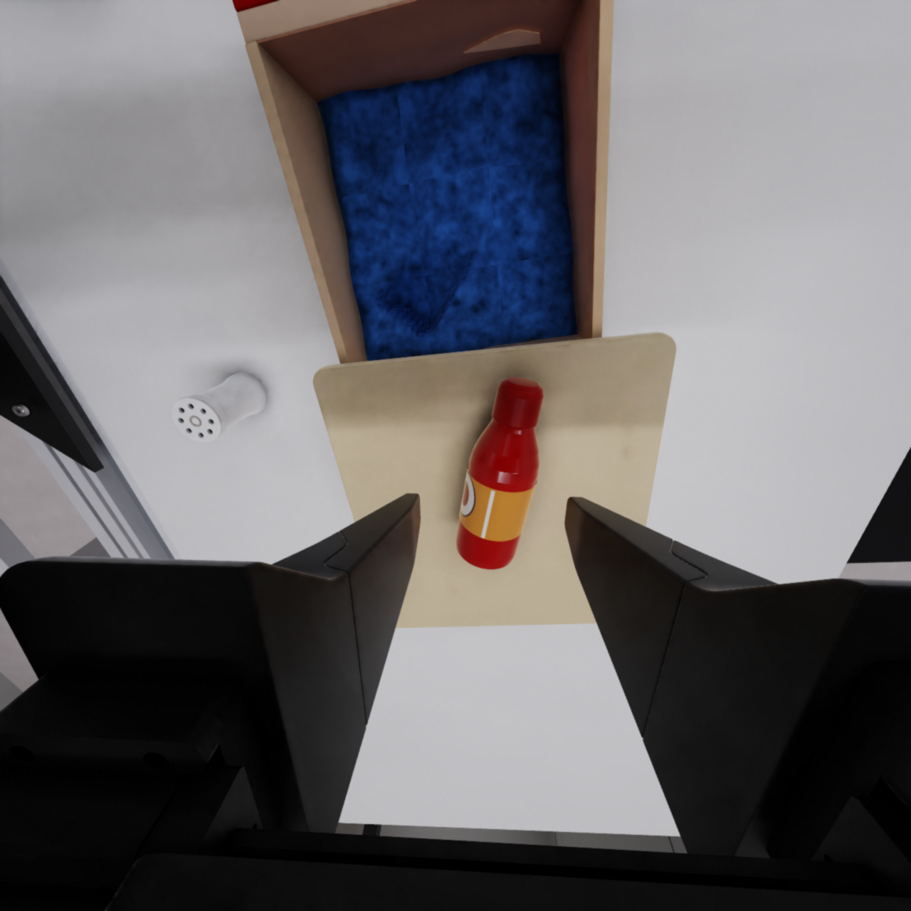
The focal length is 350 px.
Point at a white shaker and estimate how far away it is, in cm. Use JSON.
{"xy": [220, 407], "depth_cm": 21.5}
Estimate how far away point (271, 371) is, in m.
0.254
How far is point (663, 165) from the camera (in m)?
0.188
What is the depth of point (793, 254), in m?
0.204
